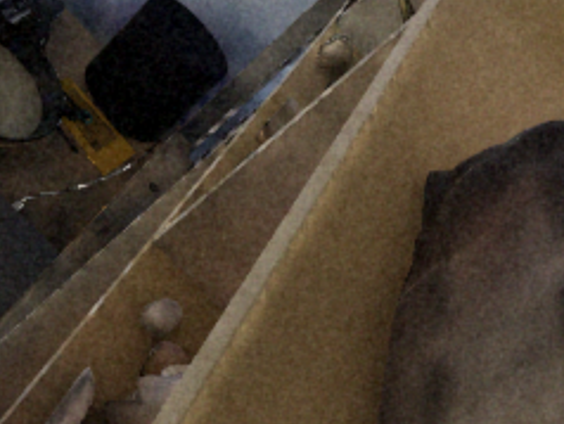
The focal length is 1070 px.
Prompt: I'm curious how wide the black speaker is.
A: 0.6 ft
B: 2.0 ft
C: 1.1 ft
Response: A

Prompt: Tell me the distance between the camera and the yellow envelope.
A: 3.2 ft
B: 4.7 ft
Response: B

